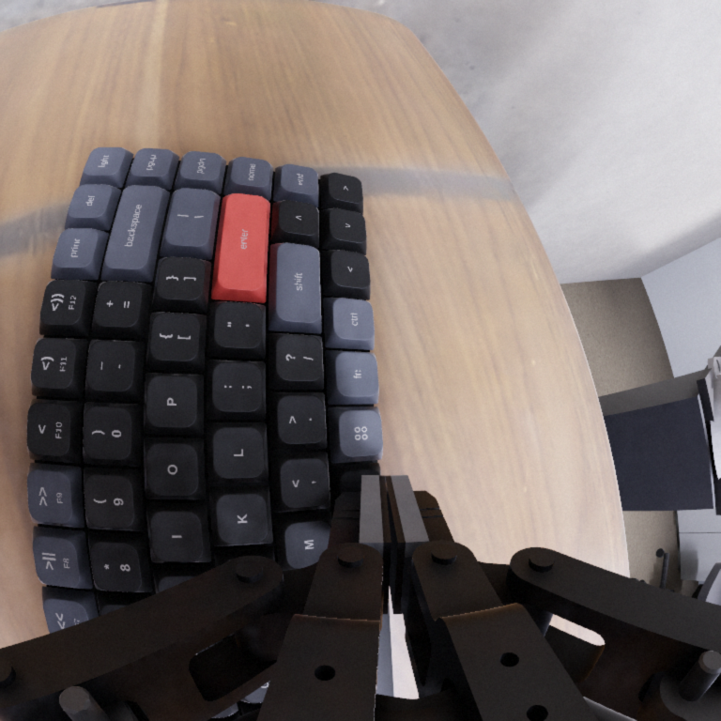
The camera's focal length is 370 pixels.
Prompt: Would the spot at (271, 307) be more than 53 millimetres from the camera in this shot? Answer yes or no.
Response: Yes.

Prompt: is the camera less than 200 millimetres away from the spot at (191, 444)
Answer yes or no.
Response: Yes.

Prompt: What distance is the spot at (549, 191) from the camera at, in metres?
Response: 0.675 metres.

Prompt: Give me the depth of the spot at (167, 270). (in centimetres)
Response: 10.3 centimetres.

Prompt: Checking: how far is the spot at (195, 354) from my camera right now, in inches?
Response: 4.0 inches.

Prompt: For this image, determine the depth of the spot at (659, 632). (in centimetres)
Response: 3.3 centimetres.

